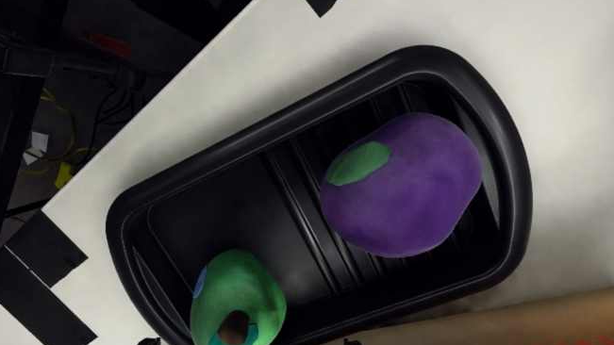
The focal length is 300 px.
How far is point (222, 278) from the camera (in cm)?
17.6
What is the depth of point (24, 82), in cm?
19.8
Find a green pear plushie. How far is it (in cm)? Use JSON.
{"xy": [229, 305], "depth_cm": 15.7}
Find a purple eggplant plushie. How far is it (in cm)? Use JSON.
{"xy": [429, 169], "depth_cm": 13.5}
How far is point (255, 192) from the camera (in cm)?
20.9
